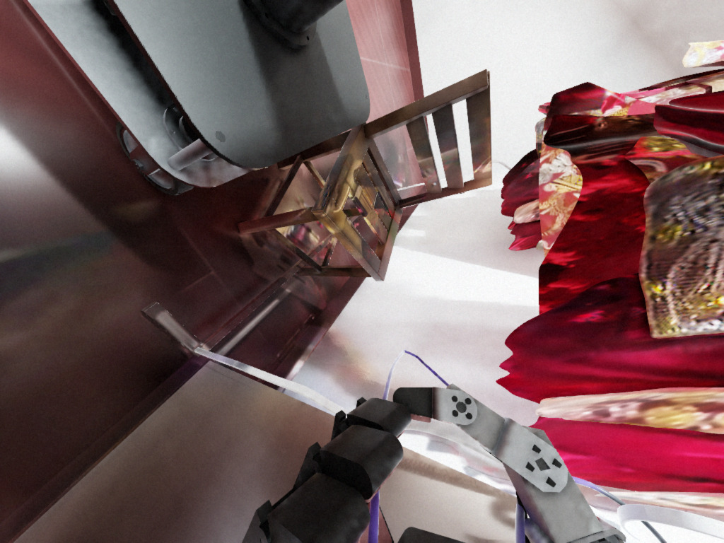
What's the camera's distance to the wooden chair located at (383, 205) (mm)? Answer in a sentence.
The wooden chair located at (383, 205) has a depth from the camera of 754 millimeters.
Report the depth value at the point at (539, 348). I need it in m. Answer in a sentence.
From the lens, the point at (539, 348) is about 0.329 meters away.
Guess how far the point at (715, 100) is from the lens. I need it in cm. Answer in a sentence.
The z-distance from the camera to the point at (715, 100) is 24.0 centimeters.
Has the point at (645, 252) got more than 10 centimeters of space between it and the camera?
yes
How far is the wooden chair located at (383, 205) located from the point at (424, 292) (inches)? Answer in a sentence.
The wooden chair located at (383, 205) and the point at (424, 292) sit about 16.7 inches from each other.
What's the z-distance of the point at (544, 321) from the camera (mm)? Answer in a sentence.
The camera is separated from the point at (544, 321) by 318 millimeters.
